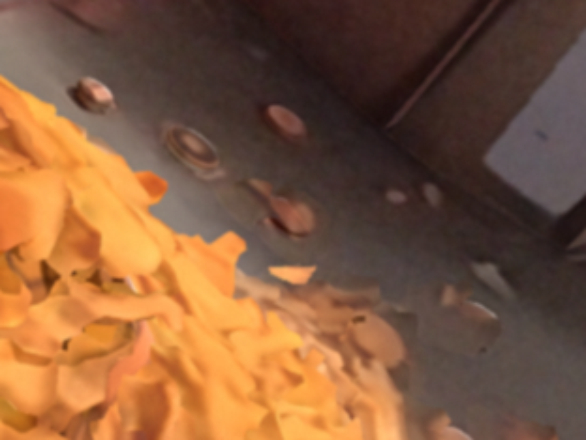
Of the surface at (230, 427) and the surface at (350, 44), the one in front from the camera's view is the surface at (230, 427).
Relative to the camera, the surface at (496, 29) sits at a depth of 106 cm.
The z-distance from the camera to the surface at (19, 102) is 47 cm.
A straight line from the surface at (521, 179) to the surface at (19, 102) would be 69 cm long.
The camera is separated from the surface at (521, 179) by 112 cm.
